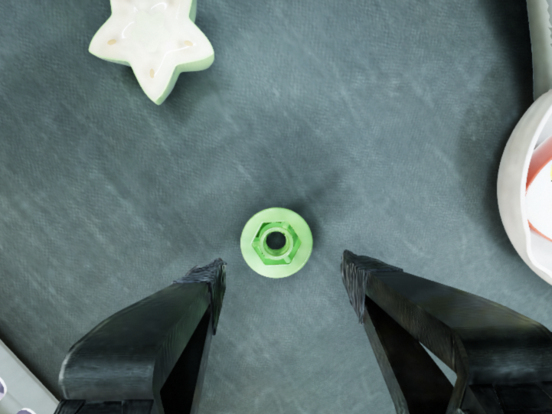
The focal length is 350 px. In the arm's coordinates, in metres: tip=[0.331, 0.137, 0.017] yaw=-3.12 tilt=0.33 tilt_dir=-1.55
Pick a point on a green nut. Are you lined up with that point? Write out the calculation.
Green nut: at (271, 261)
Going straight down, the gripper lands at: (279, 244)
Gap right in the image ≈ -0.004 m
Gap up in the image ≈ -0.007 m
Image right, in the arm's axes = (cos(yaw), sin(yaw)) = (cos(-3.12), sin(-3.12)) = (-1.000, -0.022)
Image up, in the arm's axes = (-sin(yaw), cos(yaw)) = (0.022, -1.000)
Move = gap right · image right + gap up · image up = -0.004 · (-1.000, -0.022) + (-0.007) · (0.022, -1.000) = (0.004, 0.007) m
New position = tip + move = (0.331, 0.137) + (0.004, 0.007) = (0.335, 0.144) m
Distance to move = √(0.004² + 0.007²) = 0.008 m
Lined up (within 0.02 m)? 0.008 < 0.02, so yes
